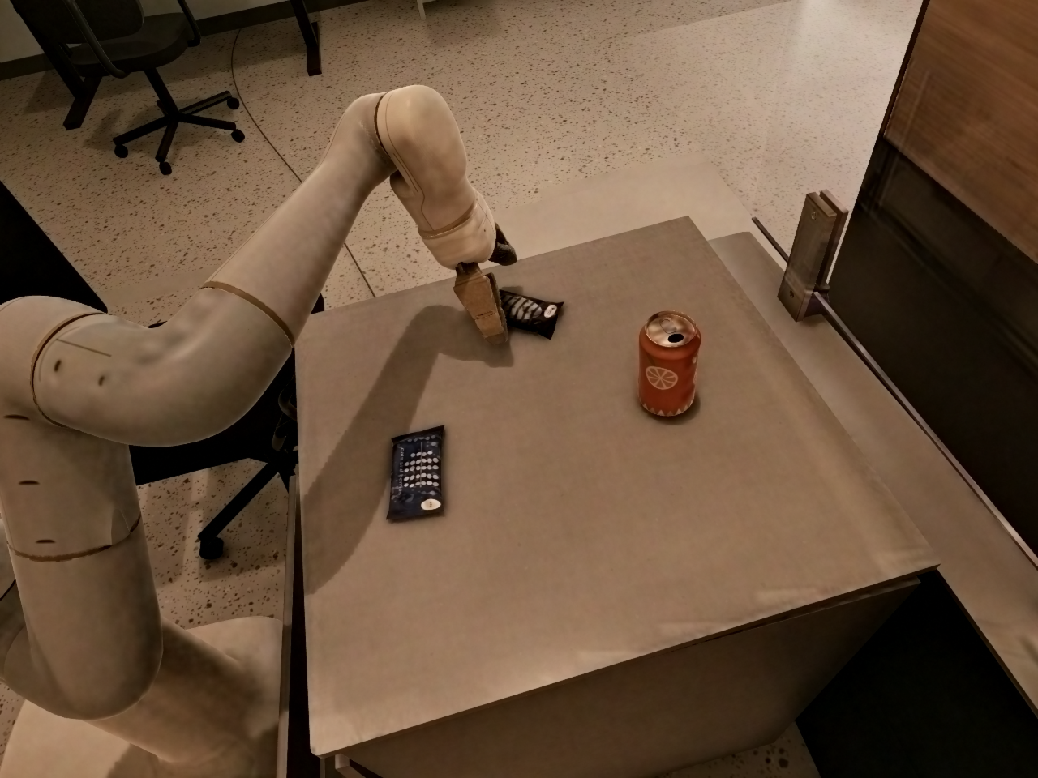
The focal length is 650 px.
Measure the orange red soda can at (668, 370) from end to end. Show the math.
True size: about 12.8 cm
Edges: (668, 415), (670, 310)
Apparent size = sqrt((670 - 668)^2 + (415 - 310)^2) = 105 px
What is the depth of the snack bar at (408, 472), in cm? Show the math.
True size: about 6.0 cm
Edges: (390, 472), (440, 472)
Apparent size = 440 - 390 = 50 px
Distance = focal length * true size / apparent size = 650 * 6.0 / 50 = 78.0 cm
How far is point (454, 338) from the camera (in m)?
0.91
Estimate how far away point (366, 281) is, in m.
2.33
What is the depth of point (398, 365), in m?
0.89
